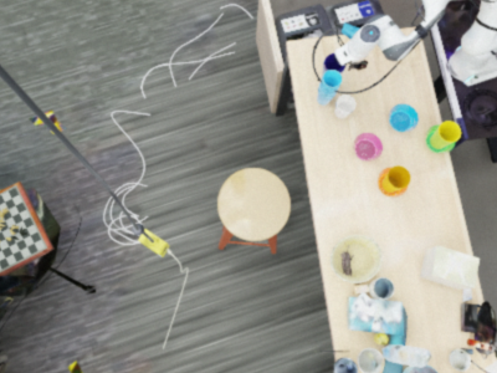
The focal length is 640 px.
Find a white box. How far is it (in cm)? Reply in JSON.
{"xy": [464, 274], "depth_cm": 233.0}
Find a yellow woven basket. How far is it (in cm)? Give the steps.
Position in the image: (369, 253)
Edges: (330, 259), (382, 259)
Size in pixels = 382 - 330 = 52 px
True size ~ 19.7 cm
Distance = focal length * true size / size in pixels = 640 * 19.7 / 52 = 242.5 cm
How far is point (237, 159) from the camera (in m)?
3.623
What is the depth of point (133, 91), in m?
3.769
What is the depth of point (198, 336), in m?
3.325
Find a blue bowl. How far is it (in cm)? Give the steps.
Position in the image: (403, 119)
Edges: (388, 118), (418, 118)
Size in pixels = 418 - 388 = 30 px
True size ~ 11.8 cm
Distance = focal length * true size / size in pixels = 640 * 11.8 / 30 = 251.7 cm
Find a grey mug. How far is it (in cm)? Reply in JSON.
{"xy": [383, 292], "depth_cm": 246.4}
